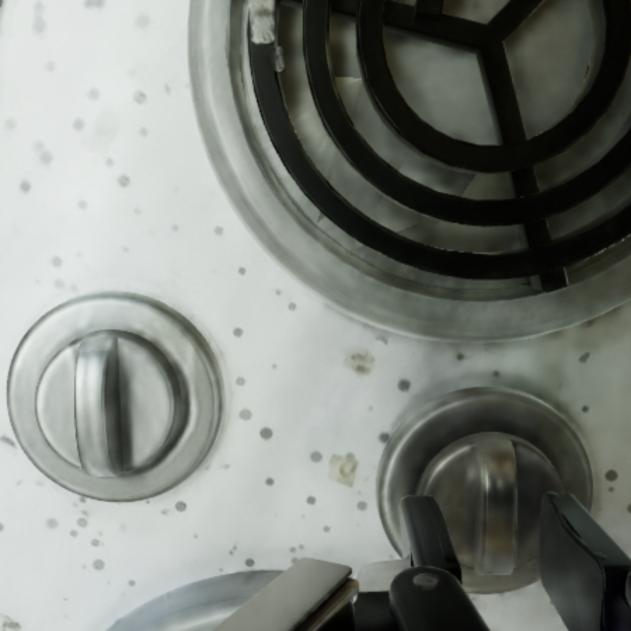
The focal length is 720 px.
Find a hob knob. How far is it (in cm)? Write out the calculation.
Pixel: (124, 376)
Endpoints: (56, 454), (159, 350)
Span in pixels = √((159 - 56)² + (454 - 350)²) = 146 px
Physical span ≈ 3.6 cm
Depth = focal length · physical span / span in pixels = 720 · 3.6 / 146 = 17.8 cm
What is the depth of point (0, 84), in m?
0.171
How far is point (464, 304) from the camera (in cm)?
16.3
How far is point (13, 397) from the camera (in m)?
0.175
